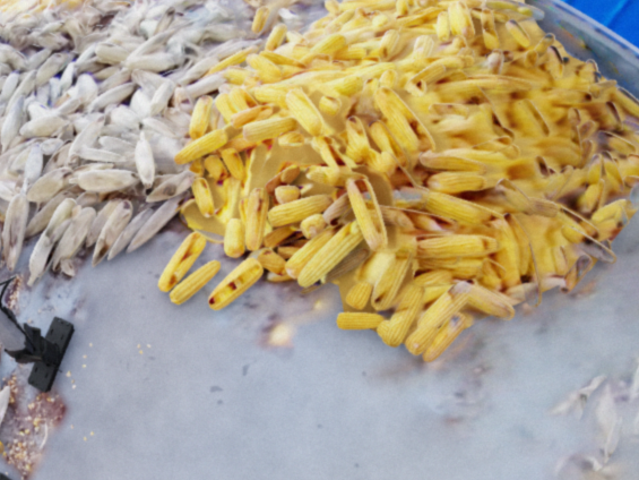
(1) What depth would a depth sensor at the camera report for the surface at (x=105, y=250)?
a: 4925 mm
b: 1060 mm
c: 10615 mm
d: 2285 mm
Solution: b
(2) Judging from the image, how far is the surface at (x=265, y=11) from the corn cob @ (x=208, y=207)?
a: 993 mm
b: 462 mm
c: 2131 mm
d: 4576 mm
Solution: a
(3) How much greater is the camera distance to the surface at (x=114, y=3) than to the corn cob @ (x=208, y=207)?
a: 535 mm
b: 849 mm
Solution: a
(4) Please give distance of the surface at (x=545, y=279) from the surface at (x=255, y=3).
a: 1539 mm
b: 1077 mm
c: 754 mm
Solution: a
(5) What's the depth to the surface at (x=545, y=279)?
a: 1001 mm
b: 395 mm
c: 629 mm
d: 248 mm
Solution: a
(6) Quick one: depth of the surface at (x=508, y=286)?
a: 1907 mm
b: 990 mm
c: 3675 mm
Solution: b
